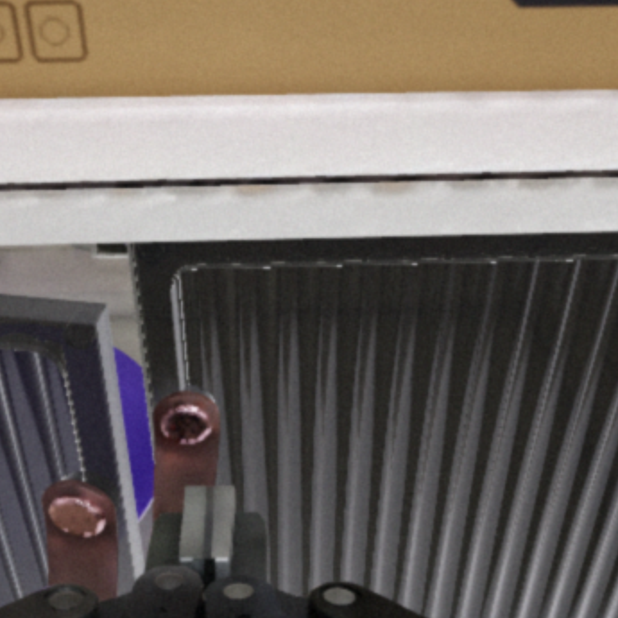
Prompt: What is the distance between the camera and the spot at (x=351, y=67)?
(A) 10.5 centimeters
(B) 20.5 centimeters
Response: B

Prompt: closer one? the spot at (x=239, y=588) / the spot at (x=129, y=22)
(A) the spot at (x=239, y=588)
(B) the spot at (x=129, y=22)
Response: A

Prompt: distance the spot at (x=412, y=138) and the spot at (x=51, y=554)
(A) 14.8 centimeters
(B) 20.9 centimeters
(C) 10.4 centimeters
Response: A

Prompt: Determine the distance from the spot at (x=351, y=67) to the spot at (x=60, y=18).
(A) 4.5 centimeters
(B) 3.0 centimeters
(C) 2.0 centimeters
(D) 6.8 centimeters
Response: D

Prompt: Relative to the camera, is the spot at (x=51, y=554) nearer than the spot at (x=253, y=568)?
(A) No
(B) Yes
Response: A

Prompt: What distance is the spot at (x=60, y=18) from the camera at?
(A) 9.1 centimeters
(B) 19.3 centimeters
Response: B

